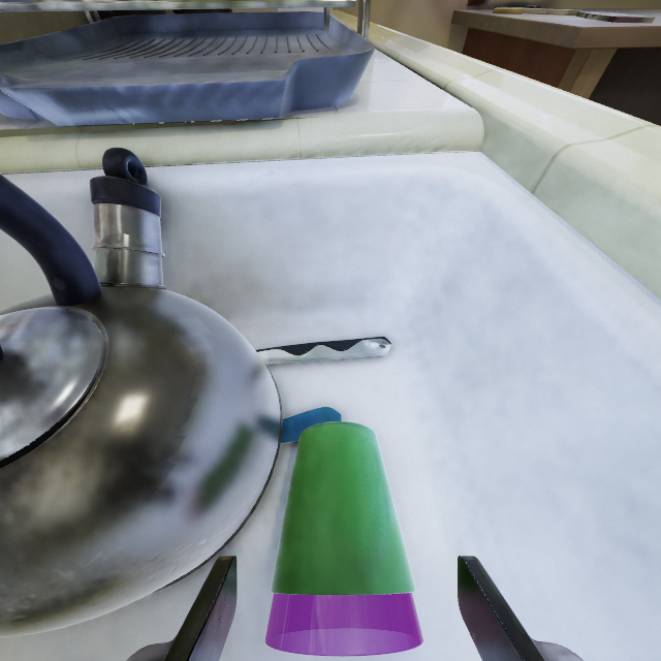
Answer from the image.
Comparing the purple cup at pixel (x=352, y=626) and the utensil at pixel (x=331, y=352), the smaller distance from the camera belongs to the purple cup.
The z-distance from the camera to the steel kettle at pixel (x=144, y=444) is 109 mm.
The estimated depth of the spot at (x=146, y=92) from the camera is 163 mm.
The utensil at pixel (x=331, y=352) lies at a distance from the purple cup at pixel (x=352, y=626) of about 185 mm.
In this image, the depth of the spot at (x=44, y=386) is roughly 101 mm.
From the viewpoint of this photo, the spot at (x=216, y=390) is 135 mm away.
